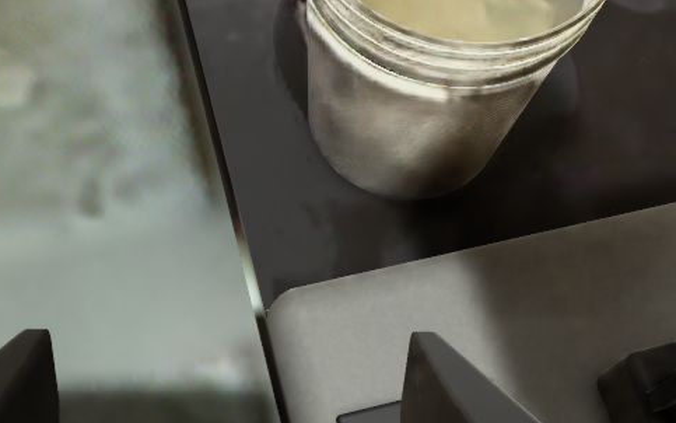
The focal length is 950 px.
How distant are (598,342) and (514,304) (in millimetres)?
84

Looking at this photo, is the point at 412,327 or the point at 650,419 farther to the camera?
the point at 412,327

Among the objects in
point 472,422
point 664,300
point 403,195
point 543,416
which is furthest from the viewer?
point 403,195

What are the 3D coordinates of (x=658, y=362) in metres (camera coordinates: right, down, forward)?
(0.268, 0.126, 0.809)

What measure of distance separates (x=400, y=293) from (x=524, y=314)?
0.117 meters

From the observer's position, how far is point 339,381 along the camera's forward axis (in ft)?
2.830

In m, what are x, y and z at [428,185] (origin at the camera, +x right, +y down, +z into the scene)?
(0.107, -0.030, 1.130)

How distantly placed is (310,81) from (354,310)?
1.059 ft

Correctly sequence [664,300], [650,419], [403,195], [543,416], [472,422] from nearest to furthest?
[472,422], [650,419], [543,416], [664,300], [403,195]

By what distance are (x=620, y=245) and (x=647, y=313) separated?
2.77 inches

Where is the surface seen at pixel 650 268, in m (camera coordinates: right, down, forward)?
(0.301, 0.055, 0.938)

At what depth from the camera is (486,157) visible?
113.1 centimetres

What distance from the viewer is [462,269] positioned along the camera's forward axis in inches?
36.25

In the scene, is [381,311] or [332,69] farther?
[332,69]

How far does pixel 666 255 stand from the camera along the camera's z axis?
3.103 ft

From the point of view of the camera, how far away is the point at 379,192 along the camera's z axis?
1160mm

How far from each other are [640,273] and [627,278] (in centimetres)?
1.4

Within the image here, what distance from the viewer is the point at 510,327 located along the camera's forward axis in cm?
90.0

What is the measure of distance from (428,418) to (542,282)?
84.1 cm

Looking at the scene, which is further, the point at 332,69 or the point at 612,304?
the point at 332,69

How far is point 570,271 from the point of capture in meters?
0.929

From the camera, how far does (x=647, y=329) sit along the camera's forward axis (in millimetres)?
912

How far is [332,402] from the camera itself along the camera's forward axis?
0.854 m
